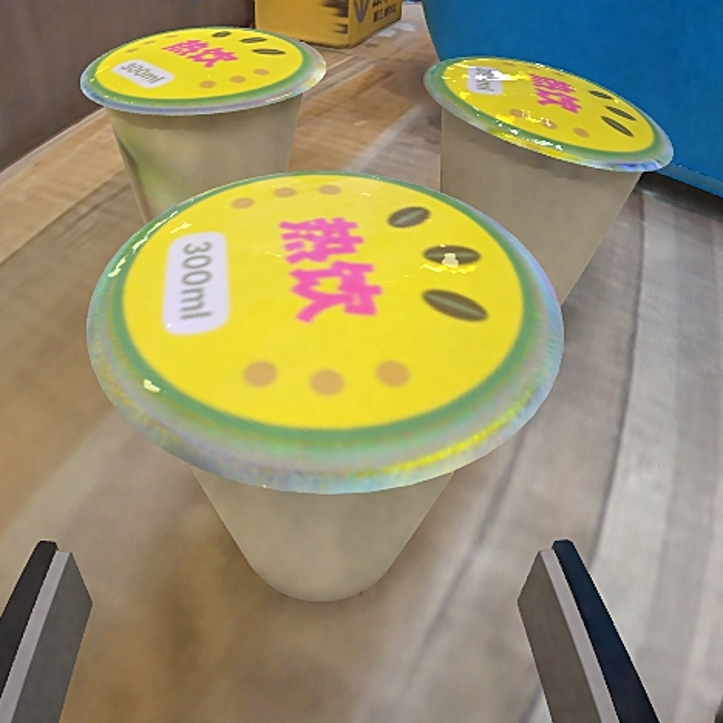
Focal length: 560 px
How far ahead, along the approach direction, is the spot at pixel (578,139) from the gripper fingers in millimetres?
96 mm
What left/right and up/down correction puts the spot at pixel (635,20) dead ahead of the jaws in millimetres?
right: 190 mm / up: 140 mm
In which direction and by how much should the end effector translate sideways to align with the sealed cup located at (359,286) in millimetres?
right: 10 mm
How far apart sideways are the gripper tips and the spot at pixel (578,139), and in what direction in millimetres?
right: 84 mm
What's the move from fingertips to the spot at pixel (297,281), per gripper axis in millimetres?
left: 2 mm / up: 49 mm / forward: 32 mm
